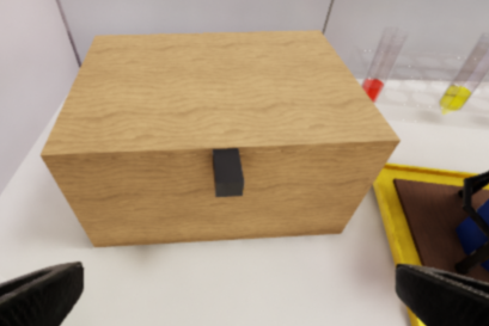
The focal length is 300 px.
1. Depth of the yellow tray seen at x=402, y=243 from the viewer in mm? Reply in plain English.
296 millimetres.
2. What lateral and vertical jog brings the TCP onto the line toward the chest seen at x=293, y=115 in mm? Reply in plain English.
57 millimetres to the right and 67 millimetres up in the gripper's frame.
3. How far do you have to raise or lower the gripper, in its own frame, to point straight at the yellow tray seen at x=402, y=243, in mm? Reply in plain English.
In the end effector's frame, the vertical correction needed to align with the yellow tray seen at x=402, y=243 is 52 millimetres down.
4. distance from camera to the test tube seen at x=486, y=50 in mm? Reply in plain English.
The camera is 356 millimetres from the test tube seen at x=486, y=50.
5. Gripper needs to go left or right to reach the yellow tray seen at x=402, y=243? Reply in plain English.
For the yellow tray seen at x=402, y=243, it's right.
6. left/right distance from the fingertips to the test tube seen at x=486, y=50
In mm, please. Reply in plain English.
Probably 321 millimetres to the right.
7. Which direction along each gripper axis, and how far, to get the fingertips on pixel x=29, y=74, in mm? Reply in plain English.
The fingertips will meet pixel x=29, y=74 after a gripper-frame move of 239 millimetres to the left, 137 millimetres up and 291 millimetres forward.
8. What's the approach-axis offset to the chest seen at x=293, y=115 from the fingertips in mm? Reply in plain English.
About 141 millimetres along the axis.
